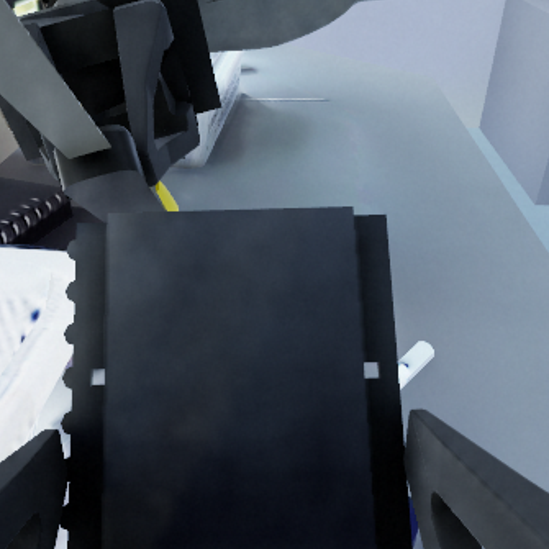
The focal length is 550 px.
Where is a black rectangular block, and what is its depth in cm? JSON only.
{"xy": [254, 490], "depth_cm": 10.2}
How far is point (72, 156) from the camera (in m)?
0.162
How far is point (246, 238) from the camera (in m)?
0.111
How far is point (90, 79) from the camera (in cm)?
25.8
